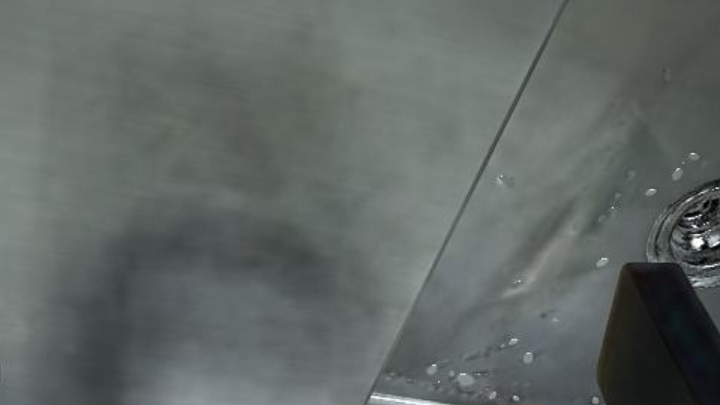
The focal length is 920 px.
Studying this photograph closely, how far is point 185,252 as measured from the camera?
0.510 meters

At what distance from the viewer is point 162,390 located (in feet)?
1.870

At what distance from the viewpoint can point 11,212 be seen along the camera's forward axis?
0.477 meters

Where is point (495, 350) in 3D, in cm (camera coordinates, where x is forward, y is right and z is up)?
(95.1, 13.8, -15.1)

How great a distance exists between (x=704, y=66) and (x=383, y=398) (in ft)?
1.461

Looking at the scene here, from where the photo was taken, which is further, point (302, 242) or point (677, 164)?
point (677, 164)

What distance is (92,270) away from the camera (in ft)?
1.665

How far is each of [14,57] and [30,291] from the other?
0.484ft

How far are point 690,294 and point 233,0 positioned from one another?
0.345m

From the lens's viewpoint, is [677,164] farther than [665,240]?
No

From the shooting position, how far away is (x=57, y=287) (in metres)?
0.511

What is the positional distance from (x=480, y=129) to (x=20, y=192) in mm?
246

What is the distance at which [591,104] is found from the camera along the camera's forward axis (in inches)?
31.35

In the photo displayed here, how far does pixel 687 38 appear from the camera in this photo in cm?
77.1

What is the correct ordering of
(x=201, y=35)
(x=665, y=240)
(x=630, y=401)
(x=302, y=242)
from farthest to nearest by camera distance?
(x=665, y=240) → (x=302, y=242) → (x=201, y=35) → (x=630, y=401)

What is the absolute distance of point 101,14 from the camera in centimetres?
42.2

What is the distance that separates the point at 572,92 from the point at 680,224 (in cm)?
25.4

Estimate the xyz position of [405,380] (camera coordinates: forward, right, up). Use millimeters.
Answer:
(953, 47, -183)

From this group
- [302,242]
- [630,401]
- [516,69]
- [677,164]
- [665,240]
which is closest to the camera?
[630,401]

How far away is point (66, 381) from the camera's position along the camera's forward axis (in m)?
0.554

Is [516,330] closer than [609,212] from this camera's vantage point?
No

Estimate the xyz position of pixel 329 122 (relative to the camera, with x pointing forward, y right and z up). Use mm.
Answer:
(475, -16, 42)
